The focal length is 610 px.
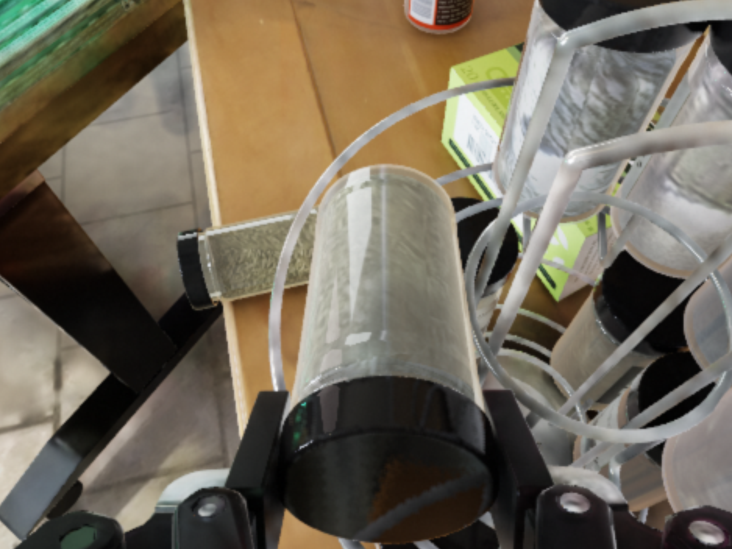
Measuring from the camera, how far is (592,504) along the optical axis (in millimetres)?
101

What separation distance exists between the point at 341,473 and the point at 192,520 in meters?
0.03

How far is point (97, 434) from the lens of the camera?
1.07 metres

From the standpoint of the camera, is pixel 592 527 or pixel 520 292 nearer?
pixel 592 527

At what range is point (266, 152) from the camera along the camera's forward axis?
41.1 cm

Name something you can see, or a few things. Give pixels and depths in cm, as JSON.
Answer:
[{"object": "wire spice rack", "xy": [553, 440], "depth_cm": 31.4}]

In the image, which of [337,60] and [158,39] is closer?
[337,60]

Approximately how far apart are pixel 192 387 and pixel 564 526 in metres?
1.23

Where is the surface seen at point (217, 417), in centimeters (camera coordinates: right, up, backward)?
(-28.9, -27.5, -122.7)

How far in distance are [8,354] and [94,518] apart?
1.38 meters

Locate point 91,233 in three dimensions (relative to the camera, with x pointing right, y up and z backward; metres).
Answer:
(-0.637, 0.100, -1.421)

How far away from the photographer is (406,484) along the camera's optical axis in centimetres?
12.4

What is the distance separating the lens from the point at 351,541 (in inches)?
5.55

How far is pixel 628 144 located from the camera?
0.288 ft

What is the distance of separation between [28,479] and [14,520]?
6.2 centimetres

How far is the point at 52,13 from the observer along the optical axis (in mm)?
585

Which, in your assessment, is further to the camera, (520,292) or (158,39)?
(158,39)

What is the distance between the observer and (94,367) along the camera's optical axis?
4.186ft
